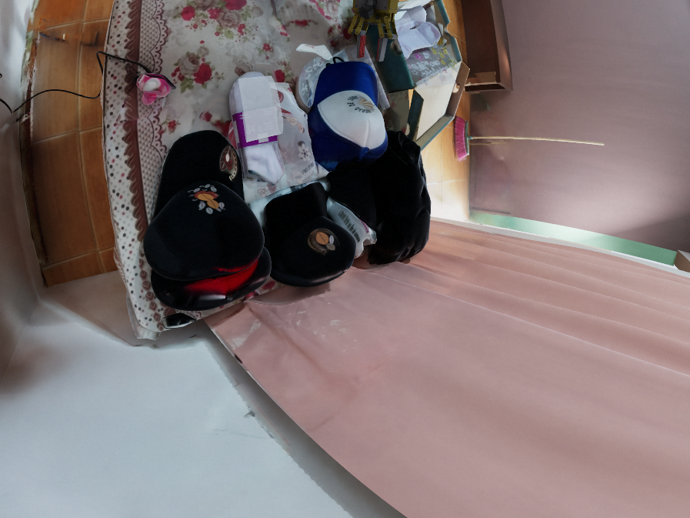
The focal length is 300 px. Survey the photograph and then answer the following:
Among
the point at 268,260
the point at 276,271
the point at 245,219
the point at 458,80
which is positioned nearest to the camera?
the point at 245,219

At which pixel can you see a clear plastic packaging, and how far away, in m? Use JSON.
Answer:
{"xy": [291, 148], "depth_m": 0.584}

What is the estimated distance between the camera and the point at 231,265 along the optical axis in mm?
449

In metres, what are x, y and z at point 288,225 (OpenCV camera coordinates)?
(-0.113, -0.067, 0.591)

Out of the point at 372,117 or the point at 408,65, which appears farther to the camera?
the point at 408,65

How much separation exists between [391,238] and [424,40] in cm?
62.2

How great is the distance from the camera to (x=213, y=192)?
17.80 inches

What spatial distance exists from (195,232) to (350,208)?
0.367 m

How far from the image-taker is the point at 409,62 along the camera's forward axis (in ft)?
2.337

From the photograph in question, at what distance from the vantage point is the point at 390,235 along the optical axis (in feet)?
2.546

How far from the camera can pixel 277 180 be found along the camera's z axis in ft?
1.921

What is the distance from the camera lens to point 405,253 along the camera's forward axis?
2.823 feet

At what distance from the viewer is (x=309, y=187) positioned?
58.3cm

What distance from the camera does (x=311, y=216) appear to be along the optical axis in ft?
1.992

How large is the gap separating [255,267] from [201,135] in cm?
25.1

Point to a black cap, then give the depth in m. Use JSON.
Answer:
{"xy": [311, 248], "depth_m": 0.594}

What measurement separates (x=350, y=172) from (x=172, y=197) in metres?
0.388

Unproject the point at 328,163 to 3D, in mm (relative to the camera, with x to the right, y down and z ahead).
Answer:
(-37, -214, 654)

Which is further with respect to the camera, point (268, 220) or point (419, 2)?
point (419, 2)
